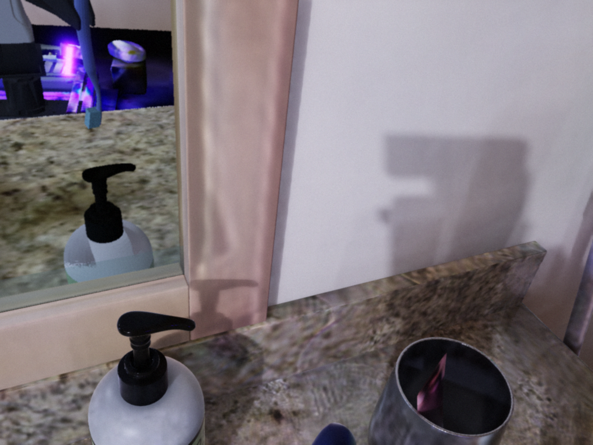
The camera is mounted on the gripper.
camera range gap the surface at column 531, row 298 over the pump bottle @ column 145, row 410 ... 0.333 m
the surface at column 372, row 316/the small toothpaste tube @ column 433, row 384 farther from lens ... the surface at column 372, row 316
lens-to-surface at column 437, row 5 distance ... 0.332 m
camera-to-surface at column 271, row 13 distance ... 0.270 m
